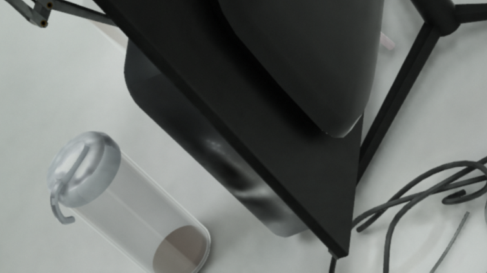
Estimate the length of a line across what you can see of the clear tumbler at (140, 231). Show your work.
Actual span ≈ 6.9 cm
Opposite edges: (122, 253), (171, 196)
Apparent span = √((171 - 122)² + (253 - 196)²) = 75 px
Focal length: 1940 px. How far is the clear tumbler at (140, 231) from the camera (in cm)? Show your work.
Depth = focal length × actual span / apparent span = 1940 × 6.9 / 75 = 178.5 cm
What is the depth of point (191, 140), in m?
1.654
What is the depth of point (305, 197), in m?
1.511
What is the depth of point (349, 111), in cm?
155.2
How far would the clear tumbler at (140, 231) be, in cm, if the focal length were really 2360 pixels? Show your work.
Depth = focal length × actual span / apparent span = 2360 × 6.9 / 75 = 217.1 cm
